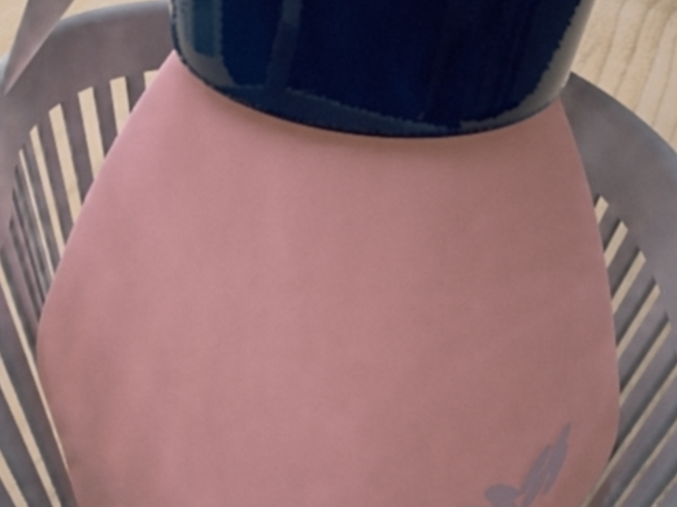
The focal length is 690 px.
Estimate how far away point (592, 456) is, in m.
0.09
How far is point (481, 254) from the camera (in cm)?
6.0
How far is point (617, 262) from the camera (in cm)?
10.6
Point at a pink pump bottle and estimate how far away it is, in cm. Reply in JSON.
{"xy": [363, 167], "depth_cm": 5.5}
